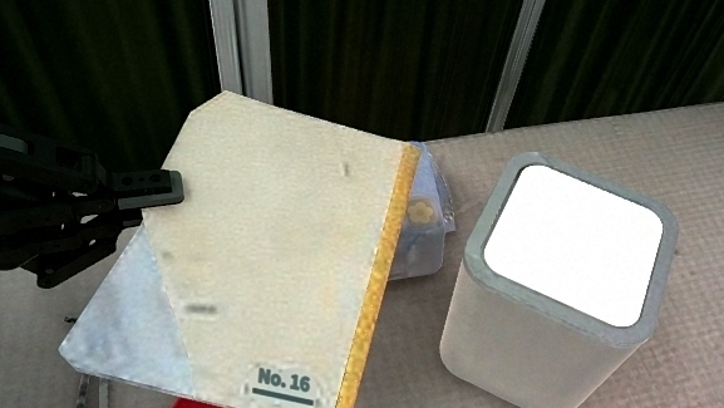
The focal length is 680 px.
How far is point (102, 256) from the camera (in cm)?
42.8
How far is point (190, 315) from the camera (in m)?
0.368
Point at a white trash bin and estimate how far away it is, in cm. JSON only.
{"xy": [546, 234], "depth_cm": 49.8}
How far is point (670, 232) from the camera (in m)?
0.511
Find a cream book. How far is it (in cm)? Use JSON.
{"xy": [314, 221], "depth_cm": 42.0}
